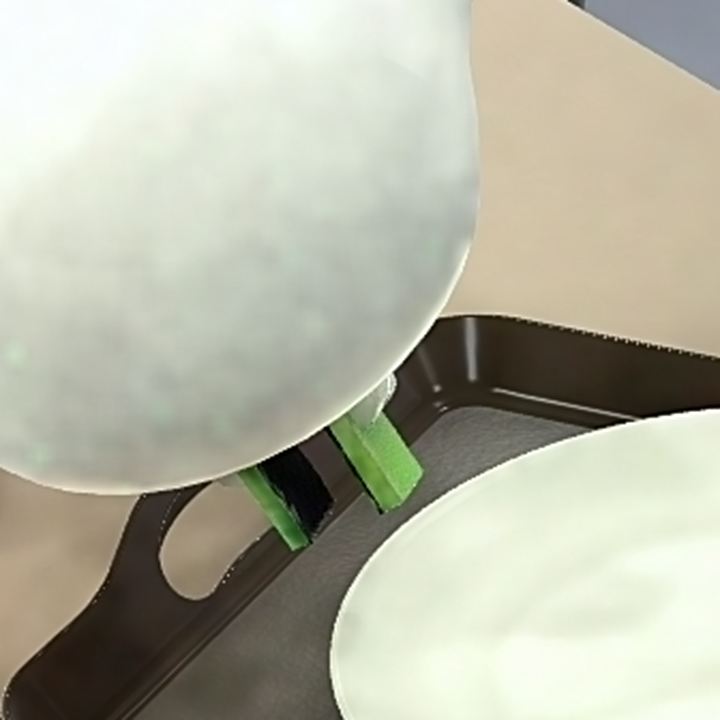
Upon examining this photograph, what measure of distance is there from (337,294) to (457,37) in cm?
4.7

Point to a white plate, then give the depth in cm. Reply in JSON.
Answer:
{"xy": [613, 573], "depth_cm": 105.6}

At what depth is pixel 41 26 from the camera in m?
0.469

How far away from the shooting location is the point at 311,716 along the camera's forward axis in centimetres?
100.9

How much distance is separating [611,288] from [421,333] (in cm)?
75.7

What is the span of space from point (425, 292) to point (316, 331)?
0.024 metres

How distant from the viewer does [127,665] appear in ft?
3.367

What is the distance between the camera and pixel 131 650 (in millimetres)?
1030

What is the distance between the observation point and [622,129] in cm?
140.0

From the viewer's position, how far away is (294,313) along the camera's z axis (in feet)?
1.601

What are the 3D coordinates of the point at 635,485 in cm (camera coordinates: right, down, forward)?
(8.9, 4.1, 109.0)

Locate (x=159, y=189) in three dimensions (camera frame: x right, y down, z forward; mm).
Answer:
(-28, -24, 470)

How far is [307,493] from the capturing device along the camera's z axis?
1026mm

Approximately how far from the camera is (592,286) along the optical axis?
4.186 feet
